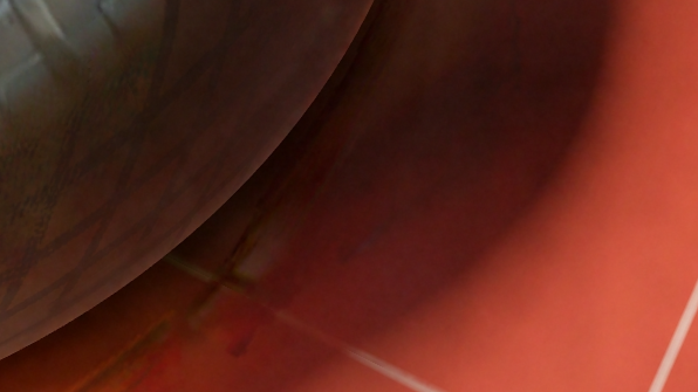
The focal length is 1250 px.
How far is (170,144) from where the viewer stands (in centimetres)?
36.6

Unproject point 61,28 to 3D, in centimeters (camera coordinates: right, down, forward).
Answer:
(-6.9, -4.0, 29.9)

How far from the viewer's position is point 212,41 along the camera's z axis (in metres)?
0.342

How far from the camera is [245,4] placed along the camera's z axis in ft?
1.131

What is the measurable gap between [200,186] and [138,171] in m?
0.054

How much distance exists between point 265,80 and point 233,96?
1.8cm

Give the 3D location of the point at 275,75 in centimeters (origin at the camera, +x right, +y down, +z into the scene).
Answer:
(-2.4, -3.9, 40.0)

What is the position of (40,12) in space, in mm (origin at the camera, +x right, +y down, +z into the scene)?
(-74, -44, 296)

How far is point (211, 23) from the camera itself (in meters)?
0.335

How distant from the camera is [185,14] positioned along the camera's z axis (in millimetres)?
322

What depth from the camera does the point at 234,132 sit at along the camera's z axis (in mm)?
404

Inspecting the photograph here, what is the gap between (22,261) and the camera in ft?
1.174

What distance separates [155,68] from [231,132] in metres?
0.076

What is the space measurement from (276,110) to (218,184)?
33 mm

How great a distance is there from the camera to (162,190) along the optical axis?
1.274 feet

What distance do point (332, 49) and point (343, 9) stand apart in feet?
0.073

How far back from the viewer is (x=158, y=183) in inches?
15.02

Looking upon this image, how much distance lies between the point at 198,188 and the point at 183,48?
0.301 ft
